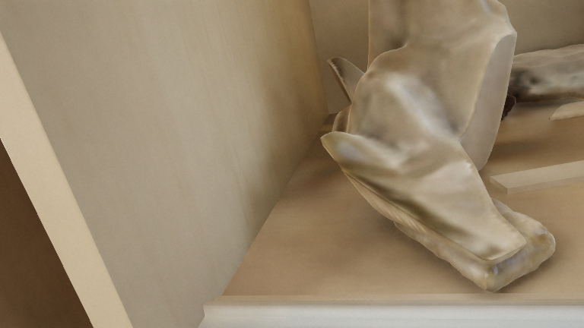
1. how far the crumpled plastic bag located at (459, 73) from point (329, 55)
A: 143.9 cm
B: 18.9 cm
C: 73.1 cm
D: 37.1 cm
D: 37.1 cm
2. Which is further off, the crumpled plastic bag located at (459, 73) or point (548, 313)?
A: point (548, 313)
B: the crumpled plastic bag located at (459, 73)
B: the crumpled plastic bag located at (459, 73)
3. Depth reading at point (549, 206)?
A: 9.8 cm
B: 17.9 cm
B: 17.9 cm
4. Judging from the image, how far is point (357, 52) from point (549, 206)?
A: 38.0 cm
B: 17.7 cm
A: 38.0 cm
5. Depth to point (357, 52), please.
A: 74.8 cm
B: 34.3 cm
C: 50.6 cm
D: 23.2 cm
C: 50.6 cm
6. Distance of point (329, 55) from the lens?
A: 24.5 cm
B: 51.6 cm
B: 51.6 cm
